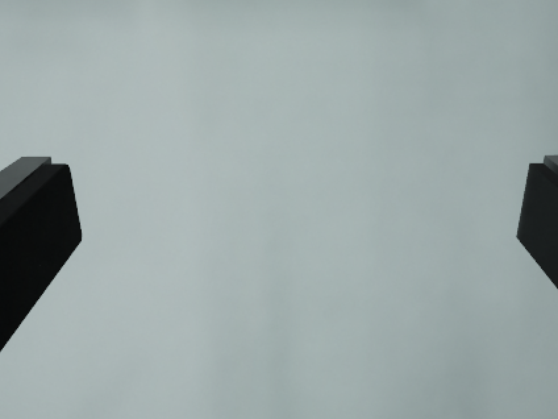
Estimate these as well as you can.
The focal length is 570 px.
quick q: the point at (20, 241) under 10 centimetres from the cam? Yes.
distance camera the point at (23, 302)
Tell me briefly. Depth: 6.8 centimetres.
What is the depth value of the point at (32, 198)? Tell me briefly. Roughly 7.1 centimetres.
In this picture, how far from the camera is the point at (41, 278)? Tell me briefly. Looks like 7.3 centimetres.
What distance separates the point at (70, 187) from the point at (16, 290)? Answer in a sentence. It's about 2.0 centimetres.
